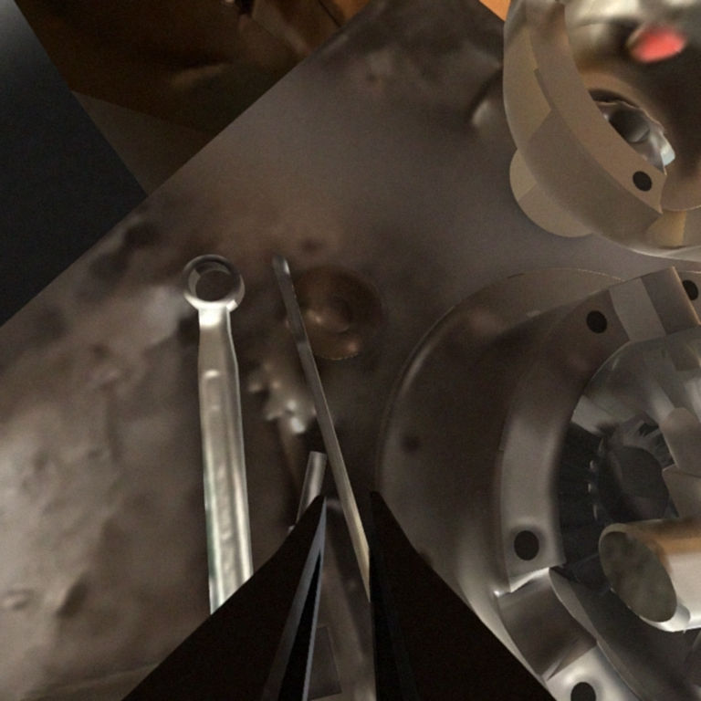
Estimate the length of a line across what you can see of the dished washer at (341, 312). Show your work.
Physical span ≈ 4.9 cm
Endpoints: (328, 265), (354, 354)
Apparent span = sqrt((354 - 328)^2 + (354 - 265)^2) = 93 px
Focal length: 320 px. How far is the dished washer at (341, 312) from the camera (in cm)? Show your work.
Depth = focal length * physical span / apparent span = 320 * 4.9 / 93 = 16.9 cm
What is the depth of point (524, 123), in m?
0.125
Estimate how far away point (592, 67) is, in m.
0.173
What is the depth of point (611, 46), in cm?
17.0
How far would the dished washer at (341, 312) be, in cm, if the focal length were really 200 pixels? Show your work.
Depth = focal length * physical span / apparent span = 200 * 4.9 / 93 = 10.5 cm
